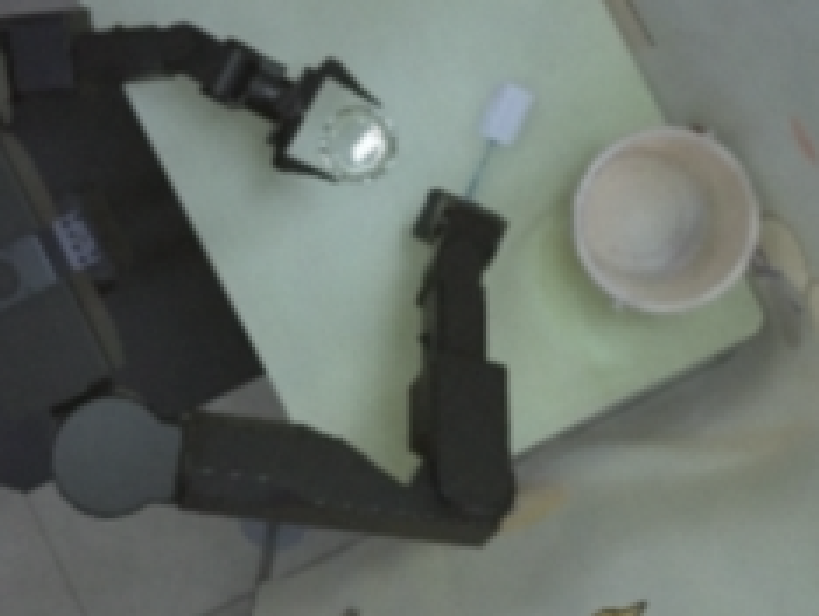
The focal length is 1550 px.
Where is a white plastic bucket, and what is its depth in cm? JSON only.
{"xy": [649, 197], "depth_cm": 197.3}
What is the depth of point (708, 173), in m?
1.890
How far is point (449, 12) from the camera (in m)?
1.988
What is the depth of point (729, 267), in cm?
181.1
